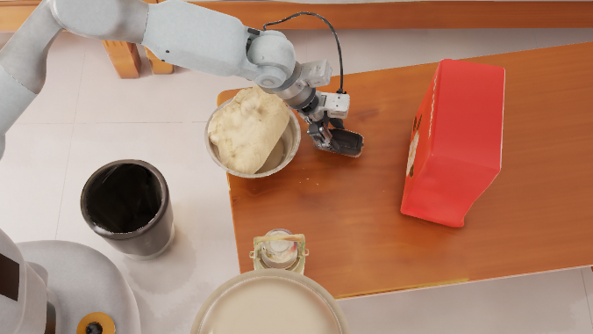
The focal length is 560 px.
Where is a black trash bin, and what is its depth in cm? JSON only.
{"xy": [146, 211], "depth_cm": 176.9}
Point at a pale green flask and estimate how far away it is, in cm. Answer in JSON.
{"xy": [300, 258], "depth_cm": 111.8}
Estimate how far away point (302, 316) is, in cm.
85.1
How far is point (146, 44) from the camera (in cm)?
100.2
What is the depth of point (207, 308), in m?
0.948
